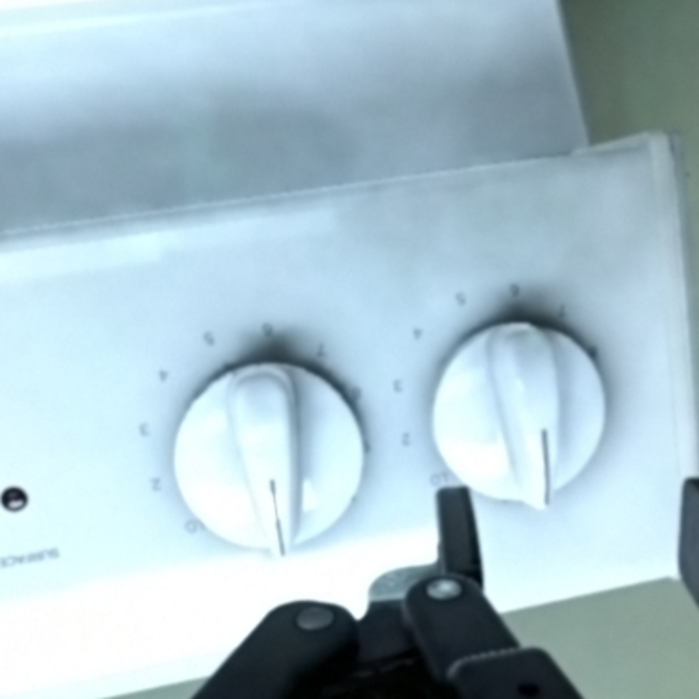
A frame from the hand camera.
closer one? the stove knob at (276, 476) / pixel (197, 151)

stove knob at (276, 476)

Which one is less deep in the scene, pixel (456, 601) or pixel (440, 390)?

pixel (456, 601)

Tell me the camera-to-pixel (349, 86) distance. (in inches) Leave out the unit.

12.1

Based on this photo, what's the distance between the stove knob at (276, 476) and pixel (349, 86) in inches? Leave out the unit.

6.2

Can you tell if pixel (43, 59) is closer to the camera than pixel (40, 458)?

no

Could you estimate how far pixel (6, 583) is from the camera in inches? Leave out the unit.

9.3

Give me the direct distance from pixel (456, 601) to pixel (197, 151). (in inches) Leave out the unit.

8.8

